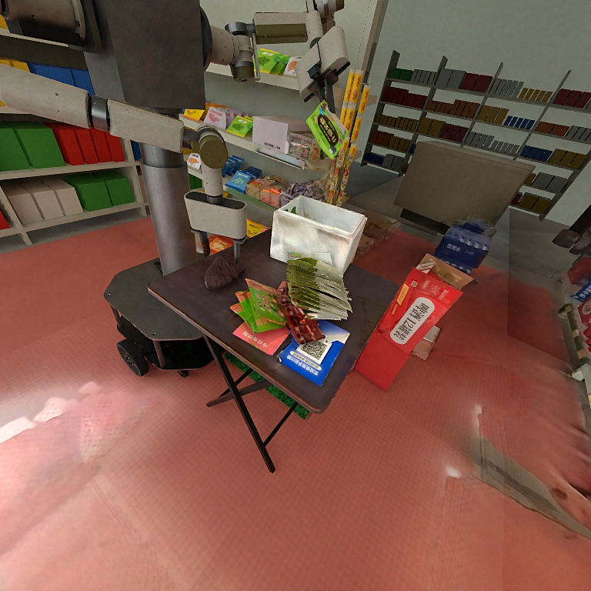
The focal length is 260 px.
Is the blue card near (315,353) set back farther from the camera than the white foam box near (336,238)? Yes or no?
no
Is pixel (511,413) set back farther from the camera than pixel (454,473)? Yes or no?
yes
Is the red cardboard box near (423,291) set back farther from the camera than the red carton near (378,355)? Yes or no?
no
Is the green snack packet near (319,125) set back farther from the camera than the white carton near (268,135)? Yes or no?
no
